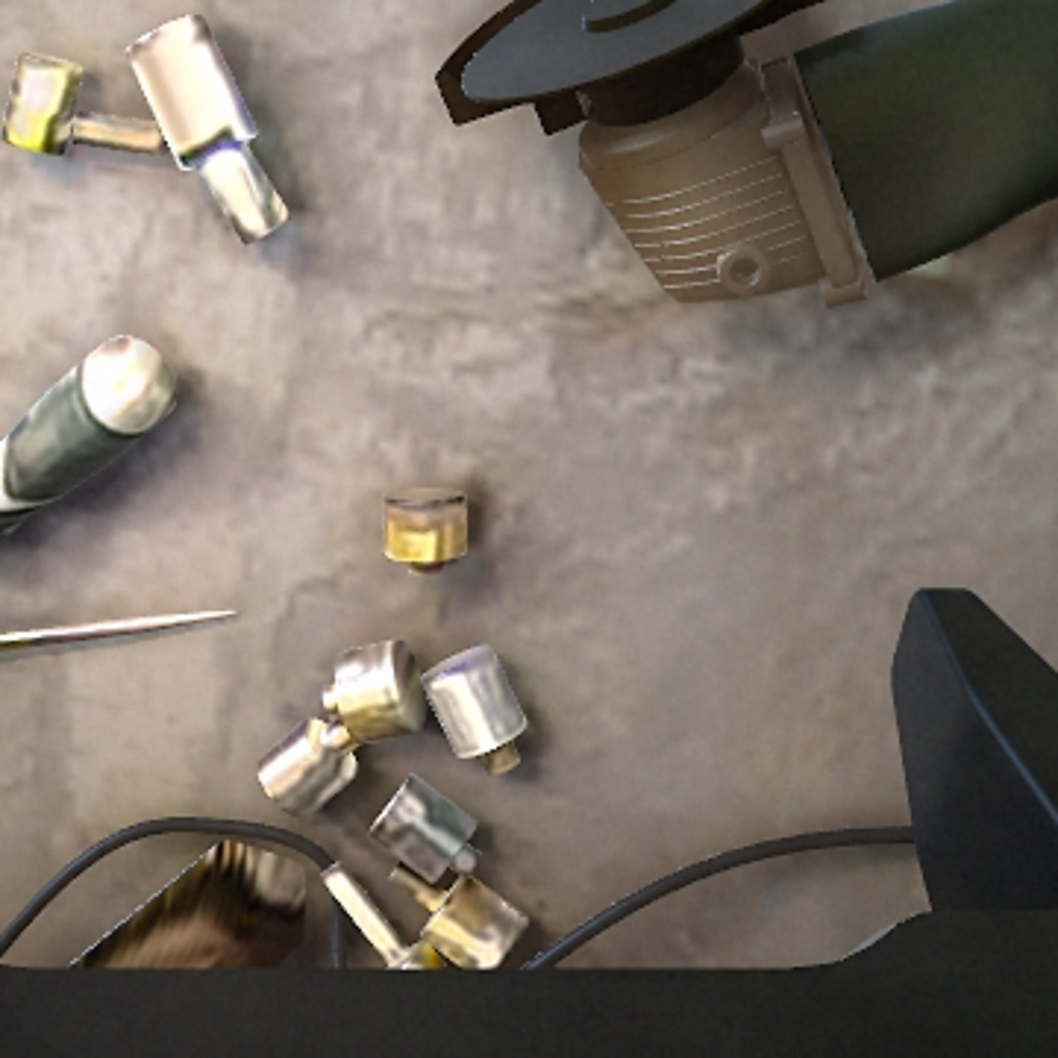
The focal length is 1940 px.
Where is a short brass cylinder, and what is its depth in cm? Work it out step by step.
Position in the image: (433, 512)
Endpoints: (424, 487), (424, 575)
Size in the image = 575 − 487 = 88 px
Real size ≈ 2.8 cm
Distance from the camera = focal length × real size / size in the image = 1940 × 2.8 / 88 = 61.7 cm
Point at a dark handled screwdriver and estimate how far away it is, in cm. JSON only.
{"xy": [19, 474], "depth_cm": 65.0}
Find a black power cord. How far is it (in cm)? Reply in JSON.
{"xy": [653, 889], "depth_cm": 61.4}
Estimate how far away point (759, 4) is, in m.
0.491
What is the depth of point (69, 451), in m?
0.641
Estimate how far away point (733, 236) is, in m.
0.540
